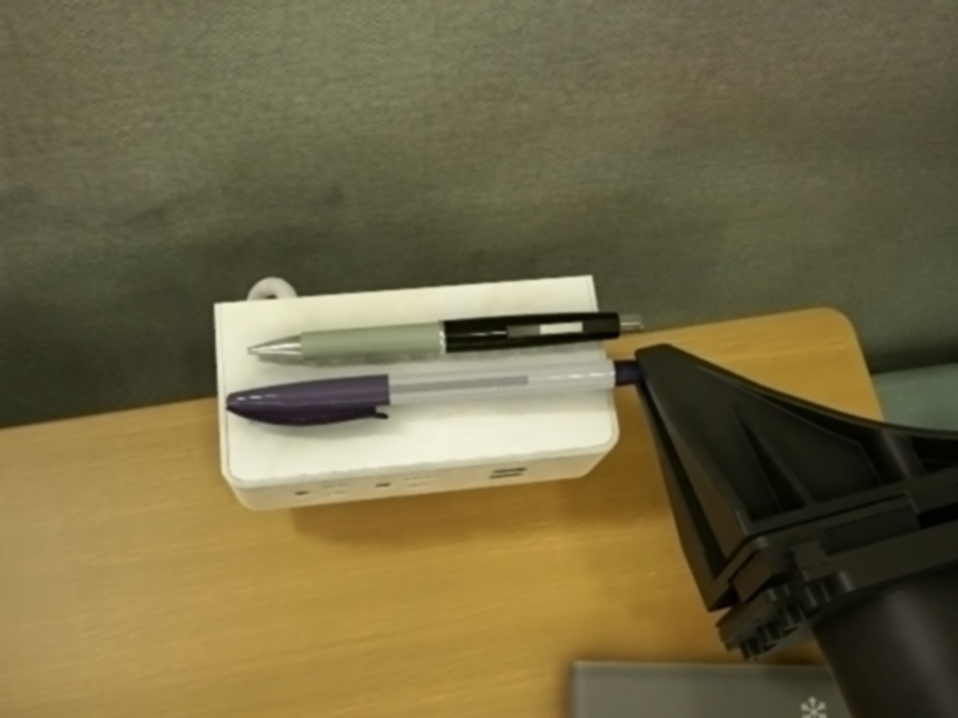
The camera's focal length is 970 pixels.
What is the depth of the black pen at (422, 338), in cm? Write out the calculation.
Physical size ~ 14.1 cm
Edges: (247, 350), (643, 323)
Apparent size = sqrt((643 - 247)**2 + (350 - 323)**2) = 397 px
Depth = focal length * physical size / apparent size = 970 * 14.1 / 397 = 34.5 cm
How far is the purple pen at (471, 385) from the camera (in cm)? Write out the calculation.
Physical size ~ 13.8 cm
Edges: (230, 412), (638, 367)
Apparent size = sqrt((638 - 230)**2 + (412 - 367)**2) = 410 px
Depth = focal length * physical size / apparent size = 970 * 13.8 / 410 = 32.6 cm
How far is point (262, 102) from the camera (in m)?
0.395
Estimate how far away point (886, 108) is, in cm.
48.9
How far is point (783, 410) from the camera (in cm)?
32.0
